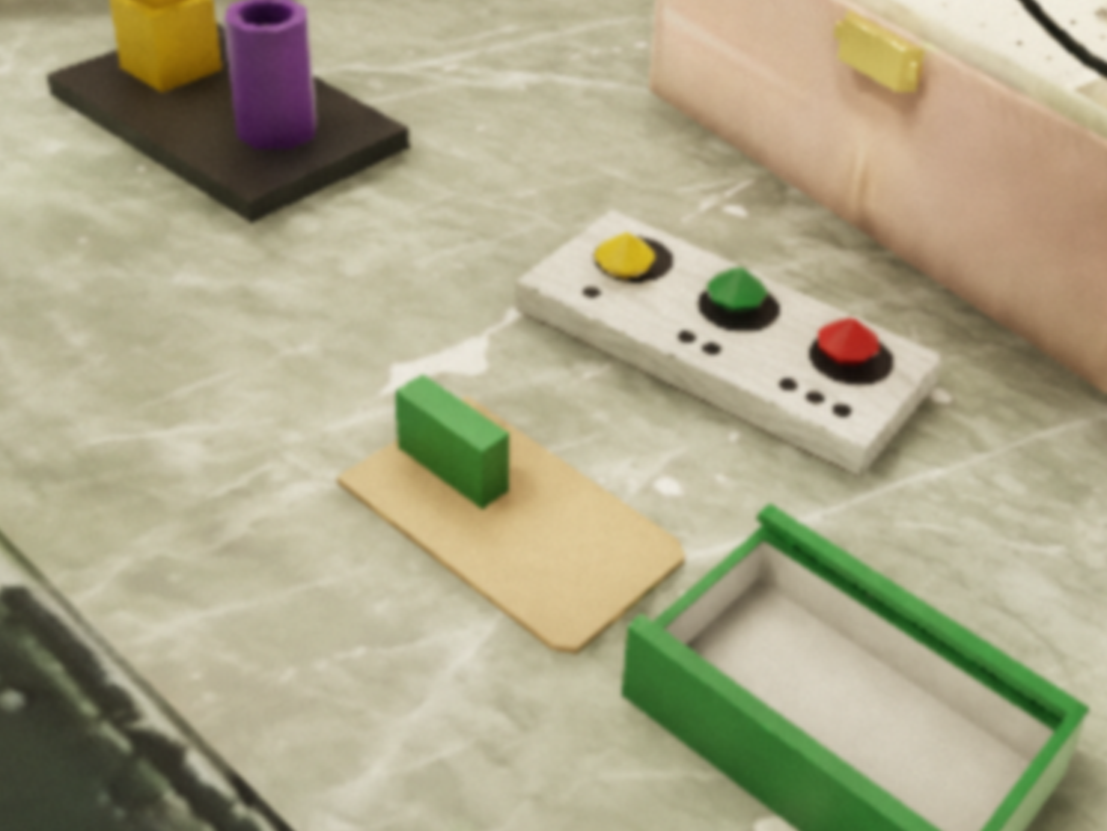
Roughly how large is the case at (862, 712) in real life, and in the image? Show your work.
Actual size ≈ 9.2 cm
Edge pixels: (690, 587), (1024, 830)
Apparent size = √((1024 − 690)² + (830 − 587)²) = 413 px
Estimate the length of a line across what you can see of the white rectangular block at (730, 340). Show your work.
Actual size ≈ 12.6 cm
Edge pixels: (547, 259), (907, 419)
Apparent size = √((907 − 547)² + (419 − 259)²) = 394 px
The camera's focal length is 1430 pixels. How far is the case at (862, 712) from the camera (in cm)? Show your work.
Distance = focal length × actual size / apparent size = 1430 × 9.2 / 413 = 31.9 cm
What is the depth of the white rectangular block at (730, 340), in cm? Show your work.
Distance = focal length × actual size / apparent size = 1430 × 12.6 / 394 = 45.7 cm
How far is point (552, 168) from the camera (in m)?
0.524
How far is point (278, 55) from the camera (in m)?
0.478
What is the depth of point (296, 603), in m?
0.352
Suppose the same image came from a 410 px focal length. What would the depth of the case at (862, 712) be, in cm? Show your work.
Distance = focal length × actual size / apparent size = 410 × 9.2 / 413 = 9.1 cm
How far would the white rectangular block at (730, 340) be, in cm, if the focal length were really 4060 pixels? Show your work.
Distance = focal length × actual size / apparent size = 4060 × 12.6 / 394 = 129.8 cm
